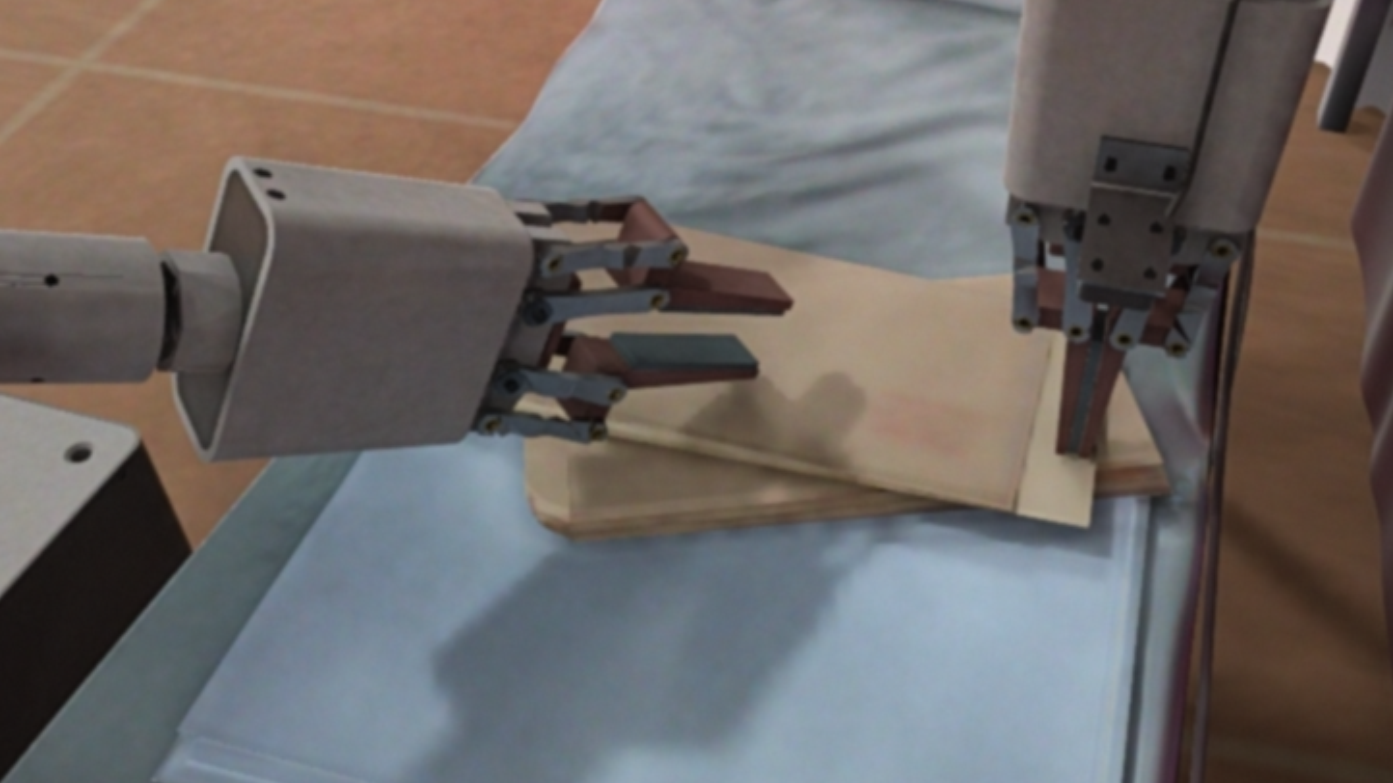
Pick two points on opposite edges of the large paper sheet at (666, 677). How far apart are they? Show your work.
Actual size ≈ 29.9 cm
Endpoints: (247, 624), (1105, 734)
Size in pixels = √((1105 - 247)² + (734 - 624)²) = 865 px
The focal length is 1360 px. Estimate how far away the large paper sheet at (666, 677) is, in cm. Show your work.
Depth = focal length · actual size / size in pixels = 1360 · 29.9 / 865 = 47.0 cm
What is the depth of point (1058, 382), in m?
0.559
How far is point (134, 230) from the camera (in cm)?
132.2
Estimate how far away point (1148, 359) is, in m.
0.595
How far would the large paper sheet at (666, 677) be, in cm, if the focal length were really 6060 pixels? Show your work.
Depth = focal length · actual size / size in pixels = 6060 · 29.9 / 865 = 209.5 cm
